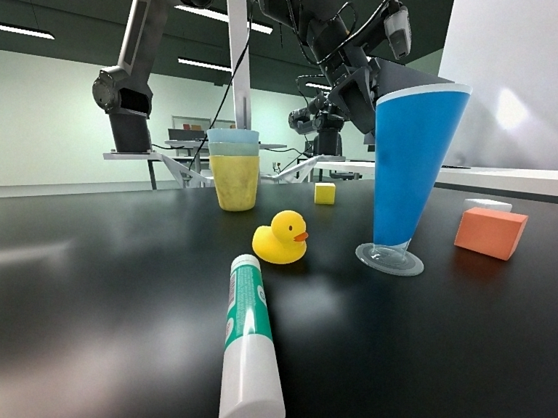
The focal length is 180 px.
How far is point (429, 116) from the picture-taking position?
10.8 centimetres

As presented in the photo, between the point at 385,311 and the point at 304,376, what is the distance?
2.36 inches

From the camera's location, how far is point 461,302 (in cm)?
11.2

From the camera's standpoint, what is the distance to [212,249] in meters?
0.172

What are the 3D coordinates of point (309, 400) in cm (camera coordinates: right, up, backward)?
(1.1, -6.9, -6.6)

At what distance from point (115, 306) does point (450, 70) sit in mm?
1562

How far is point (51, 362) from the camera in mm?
77

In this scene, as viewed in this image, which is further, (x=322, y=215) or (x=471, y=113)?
(x=471, y=113)

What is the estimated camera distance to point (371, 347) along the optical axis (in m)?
0.085

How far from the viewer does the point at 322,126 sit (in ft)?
2.123

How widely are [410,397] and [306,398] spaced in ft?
0.125

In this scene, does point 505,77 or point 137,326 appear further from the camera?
point 505,77

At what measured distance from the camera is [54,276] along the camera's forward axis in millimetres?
131

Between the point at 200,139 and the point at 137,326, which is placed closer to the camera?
the point at 137,326

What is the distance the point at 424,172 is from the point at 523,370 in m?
0.101

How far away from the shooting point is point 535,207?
1.093ft

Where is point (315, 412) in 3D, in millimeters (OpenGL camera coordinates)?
(13, -70, -63)

